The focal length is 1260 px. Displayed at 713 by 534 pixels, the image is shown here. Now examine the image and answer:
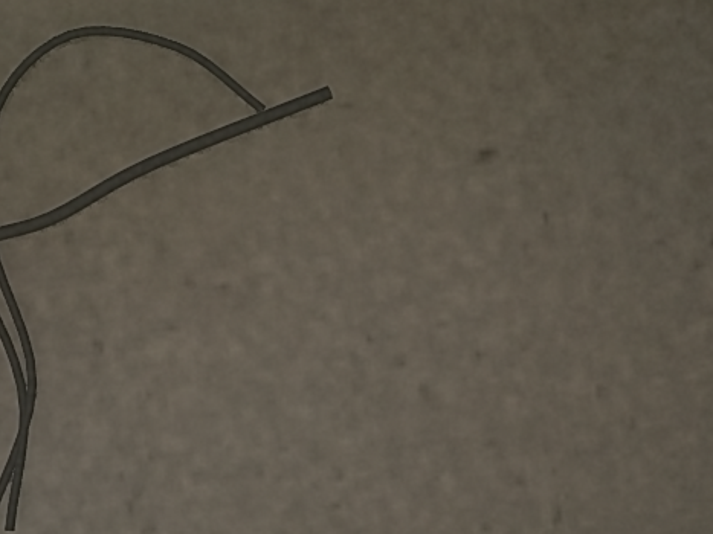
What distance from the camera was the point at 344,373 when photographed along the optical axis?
719 mm

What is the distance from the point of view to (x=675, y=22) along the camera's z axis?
76.8cm

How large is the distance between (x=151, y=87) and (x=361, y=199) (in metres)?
0.14

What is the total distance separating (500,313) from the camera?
28.89 inches

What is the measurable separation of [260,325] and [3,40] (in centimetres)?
21.9

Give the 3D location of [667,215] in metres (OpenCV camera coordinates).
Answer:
(0.182, -0.029, 0.752)

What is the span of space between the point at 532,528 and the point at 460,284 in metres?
0.15

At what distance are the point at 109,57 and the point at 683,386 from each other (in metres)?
0.38

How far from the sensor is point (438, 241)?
2.413 feet

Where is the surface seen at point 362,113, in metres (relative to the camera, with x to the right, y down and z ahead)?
(0.003, -0.088, 0.740)

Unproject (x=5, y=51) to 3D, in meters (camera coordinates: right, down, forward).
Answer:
(-0.201, -0.123, 0.722)

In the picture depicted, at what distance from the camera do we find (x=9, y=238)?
0.71 metres

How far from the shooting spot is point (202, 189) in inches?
28.51

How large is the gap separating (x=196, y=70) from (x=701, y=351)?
1.101ft

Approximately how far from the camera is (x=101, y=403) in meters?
0.70

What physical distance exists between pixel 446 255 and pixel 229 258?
0.12 m

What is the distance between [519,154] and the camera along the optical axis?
74.7 centimetres

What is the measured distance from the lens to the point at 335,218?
730 millimetres
